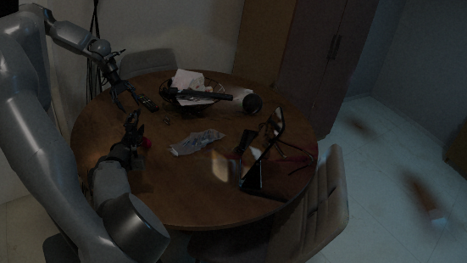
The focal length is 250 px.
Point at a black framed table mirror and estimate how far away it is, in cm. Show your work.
Location: (247, 170)
Opposite edges: (244, 188), (276, 107)
Size in pixels = sqrt((276 - 244)^2 + (188 - 107)^2) = 87 px
Physical size ≈ 28.7 cm
Depth = focal length * physical size / size in pixels = 250 * 28.7 / 87 = 82.5 cm
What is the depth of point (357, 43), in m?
1.90
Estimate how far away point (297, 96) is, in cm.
184.8
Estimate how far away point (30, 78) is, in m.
0.26
